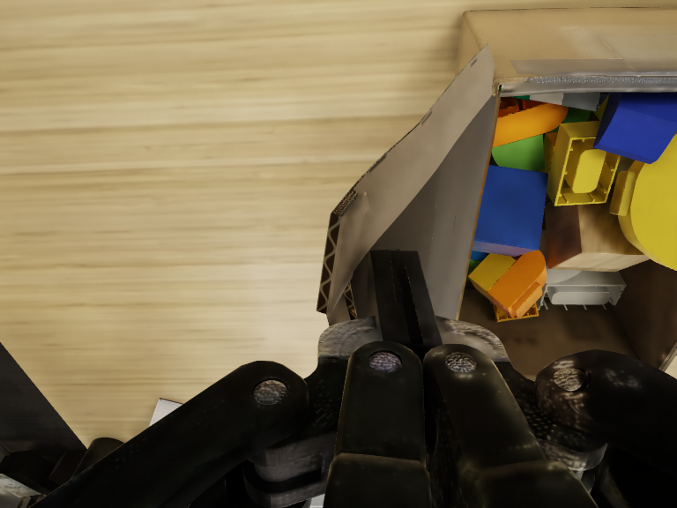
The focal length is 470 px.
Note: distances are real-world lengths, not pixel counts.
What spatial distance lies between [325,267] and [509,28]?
0.219 metres

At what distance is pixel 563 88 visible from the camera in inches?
8.33

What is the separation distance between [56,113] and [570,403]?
1.247 feet

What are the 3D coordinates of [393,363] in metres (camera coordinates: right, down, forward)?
(0.009, 0.018, 0.076)

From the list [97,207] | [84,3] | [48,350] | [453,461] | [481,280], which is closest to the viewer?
[453,461]

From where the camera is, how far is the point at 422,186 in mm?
152

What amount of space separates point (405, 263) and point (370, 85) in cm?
24.0

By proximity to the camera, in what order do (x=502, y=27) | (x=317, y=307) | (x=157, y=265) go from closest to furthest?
1. (x=317, y=307)
2. (x=502, y=27)
3. (x=157, y=265)

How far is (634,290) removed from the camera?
368mm

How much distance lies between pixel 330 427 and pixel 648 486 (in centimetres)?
5.0

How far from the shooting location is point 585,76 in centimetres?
20.8

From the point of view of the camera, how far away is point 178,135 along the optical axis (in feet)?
1.143

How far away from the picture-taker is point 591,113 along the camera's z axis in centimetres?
31.5

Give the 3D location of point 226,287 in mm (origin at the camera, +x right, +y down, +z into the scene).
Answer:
(-106, 31, 450)

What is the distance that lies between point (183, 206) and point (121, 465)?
35.1cm

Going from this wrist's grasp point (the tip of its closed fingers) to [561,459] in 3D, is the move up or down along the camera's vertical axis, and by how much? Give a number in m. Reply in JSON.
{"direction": "down", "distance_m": 0.024}

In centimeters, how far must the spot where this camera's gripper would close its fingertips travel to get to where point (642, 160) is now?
21.4

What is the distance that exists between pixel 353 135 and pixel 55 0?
0.675 ft

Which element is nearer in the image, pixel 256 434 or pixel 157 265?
pixel 256 434

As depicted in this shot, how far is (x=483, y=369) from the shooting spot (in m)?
0.075

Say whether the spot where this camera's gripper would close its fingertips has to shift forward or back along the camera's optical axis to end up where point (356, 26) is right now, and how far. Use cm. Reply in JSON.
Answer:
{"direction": "forward", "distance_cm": 17.4}

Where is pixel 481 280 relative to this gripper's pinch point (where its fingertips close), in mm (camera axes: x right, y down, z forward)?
(94, 13, 233)

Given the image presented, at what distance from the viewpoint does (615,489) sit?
0.078 metres

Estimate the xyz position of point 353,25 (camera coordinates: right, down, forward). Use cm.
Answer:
(0.9, -14.3, 29.5)

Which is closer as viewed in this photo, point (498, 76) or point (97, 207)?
point (498, 76)

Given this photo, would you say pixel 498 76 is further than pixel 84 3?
No

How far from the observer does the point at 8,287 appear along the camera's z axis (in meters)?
0.461
